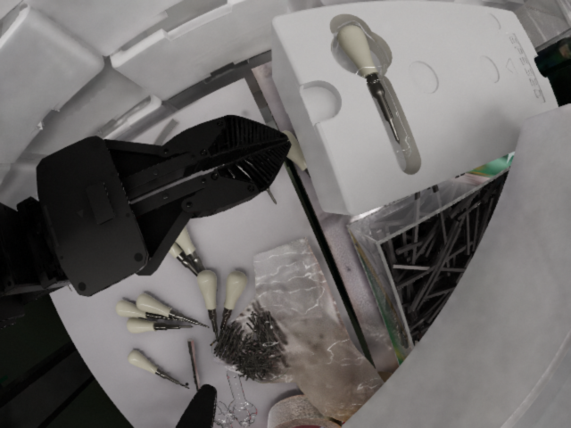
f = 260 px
Q1. Need depth of the point at (429, 101) from the camera. Use a full sentence.
A1. The point at (429, 101) is at a depth of 16.4 cm.

Q2. Quick one: depth of the point at (353, 372)? Use a full sentence.
A2. The distance from the camera to the point at (353, 372) is 25.3 cm.

Q3. how far away is the cream handled screwdriver seen at (129, 311) from the camera in this shot
Use a full sentence.
A3. The z-distance from the camera to the cream handled screwdriver seen at (129, 311) is 27.9 cm.

Q4. The white foam insert seen at (374, 115) or the thin metal rod seen at (195, 375): which one is farther away from the camera? Use a full sentence.
A4. Between the white foam insert seen at (374, 115) and the thin metal rod seen at (195, 375), the object deeper in the scene is the thin metal rod.

Q5. From where this photo was taken, how far away is the point at (427, 267)? Use a full sentence.
A5. In camera coordinates, the point at (427, 267) has a depth of 23.3 cm.

Q6. Please compute the straight-line distance between the thin metal rod seen at (195, 375) and the white foam insert seen at (374, 115). Use a full sentence.
A6. A string stretched from the thin metal rod seen at (195, 375) to the white foam insert seen at (374, 115) would measure 37.5 cm.

Q7. Compare the point at (152, 322) with the point at (223, 198): which one is closer to the camera? Use a full sentence.
A7. For the point at (152, 322) versus the point at (223, 198), closer to the camera is the point at (223, 198).

Q8. So how far is the point at (152, 322) from the cream handled screwdriver seen at (129, 311)? Use a full sentence.
A8. The actual distance between the point at (152, 322) and the cream handled screwdriver seen at (129, 311) is close to 3.3 cm.

